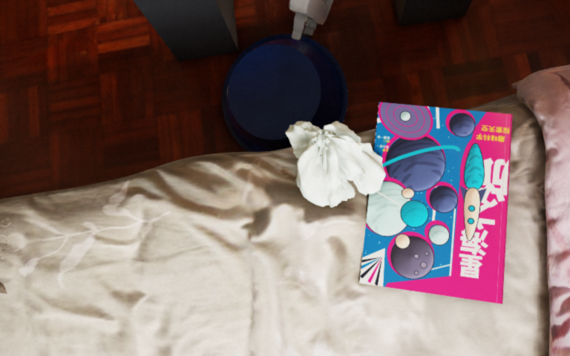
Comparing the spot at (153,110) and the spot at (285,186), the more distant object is the spot at (153,110).
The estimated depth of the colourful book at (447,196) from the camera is 20.2 inches.
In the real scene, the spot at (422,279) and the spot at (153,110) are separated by 29.4 inches, point to point.
